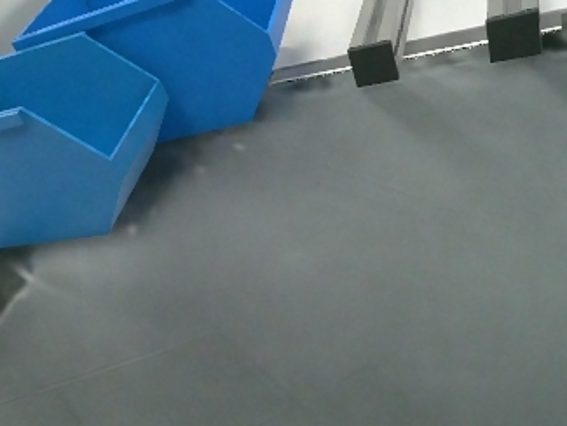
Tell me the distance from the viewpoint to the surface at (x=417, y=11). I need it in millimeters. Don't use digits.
five hundred forty-one millimetres
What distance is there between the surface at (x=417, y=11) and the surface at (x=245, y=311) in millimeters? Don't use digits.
three hundred twenty millimetres
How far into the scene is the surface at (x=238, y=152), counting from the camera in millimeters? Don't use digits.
four hundred sixty-four millimetres
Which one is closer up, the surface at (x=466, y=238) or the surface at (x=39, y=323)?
the surface at (x=466, y=238)
